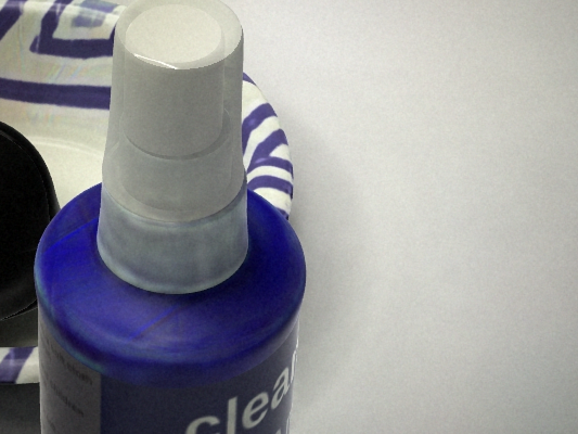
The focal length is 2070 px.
Query: Which one is deeper in the image, the point at (x=3, y=250) or the point at (x=269, y=1)?
[a] the point at (x=3, y=250)
[b] the point at (x=269, y=1)
Result: b
Query: Quick one: depth of the point at (x=517, y=239)?
[a] 0.179 metres
[b] 0.600 metres
[c] 0.098 metres
[d] 0.328 metres
Result: b
Query: Check whether the distance from the camera to the point at (x=432, y=413) is below 0.3 metres.
[a] No
[b] Yes
Result: a
Query: Would you say the point at (x=18, y=349) lies more than 1 metre from where the camera is?
[a] Yes
[b] No
Result: b
